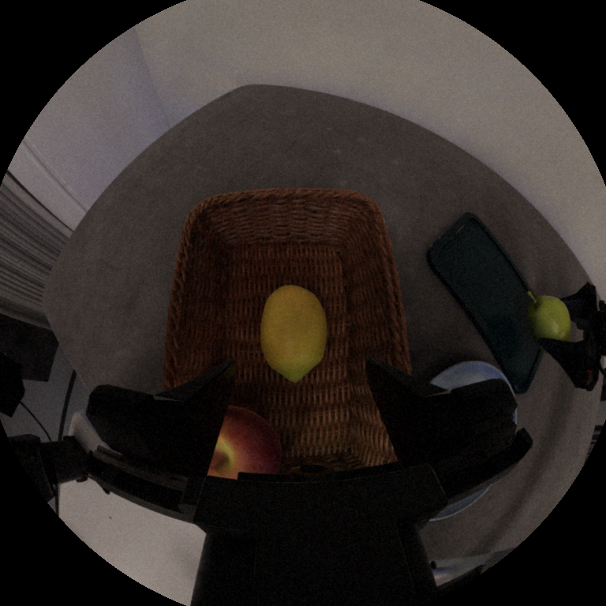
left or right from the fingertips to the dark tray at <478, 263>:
right
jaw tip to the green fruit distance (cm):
30.5
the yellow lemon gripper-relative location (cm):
1.4 left, 0.4 up and 2.5 forward
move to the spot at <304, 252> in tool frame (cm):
0.4 right, 6.1 up and 13.0 forward
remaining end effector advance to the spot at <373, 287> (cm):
7.0
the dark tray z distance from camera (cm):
24.8
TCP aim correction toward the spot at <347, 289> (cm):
5.0 right and 2.4 up
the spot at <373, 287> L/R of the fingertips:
right
